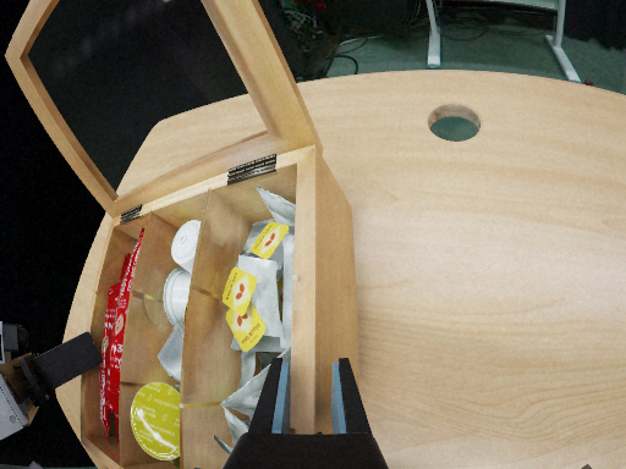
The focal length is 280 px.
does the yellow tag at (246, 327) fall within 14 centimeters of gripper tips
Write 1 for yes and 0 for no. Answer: 1
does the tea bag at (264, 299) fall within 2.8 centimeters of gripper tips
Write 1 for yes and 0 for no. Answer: 0
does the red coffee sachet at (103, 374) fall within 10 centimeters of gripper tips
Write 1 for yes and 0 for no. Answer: 0
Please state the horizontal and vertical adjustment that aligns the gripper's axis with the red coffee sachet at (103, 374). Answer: 18.1 centimeters left, then 6.7 centimeters down
